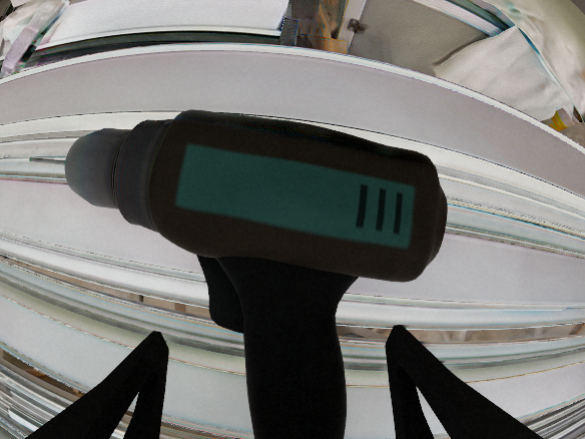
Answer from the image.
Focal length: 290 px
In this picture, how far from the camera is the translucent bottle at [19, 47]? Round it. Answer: Roughly 21cm
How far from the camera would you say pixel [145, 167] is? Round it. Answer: Roughly 9cm
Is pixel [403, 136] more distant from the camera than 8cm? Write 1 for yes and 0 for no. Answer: 1
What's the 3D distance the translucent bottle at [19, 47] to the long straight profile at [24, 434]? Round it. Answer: Roughly 48cm
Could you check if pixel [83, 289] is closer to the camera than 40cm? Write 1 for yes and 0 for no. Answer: 1
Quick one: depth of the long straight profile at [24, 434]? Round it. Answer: Roughly 13cm
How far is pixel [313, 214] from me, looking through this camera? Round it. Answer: Roughly 9cm
